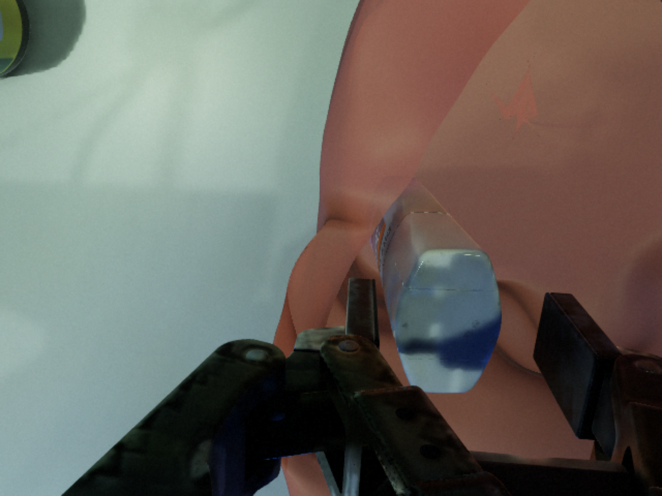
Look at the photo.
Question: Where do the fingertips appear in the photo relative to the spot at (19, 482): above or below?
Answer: Above.

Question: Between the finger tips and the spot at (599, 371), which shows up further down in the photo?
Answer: The spot at (599, 371).

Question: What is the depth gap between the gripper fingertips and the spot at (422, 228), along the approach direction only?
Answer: 0.023 metres.

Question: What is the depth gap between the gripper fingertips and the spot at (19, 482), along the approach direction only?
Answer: 0.117 metres.

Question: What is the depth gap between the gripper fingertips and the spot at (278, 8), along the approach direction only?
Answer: 0.120 metres.

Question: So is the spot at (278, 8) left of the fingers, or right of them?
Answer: Left.

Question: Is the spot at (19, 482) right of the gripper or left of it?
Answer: Left.

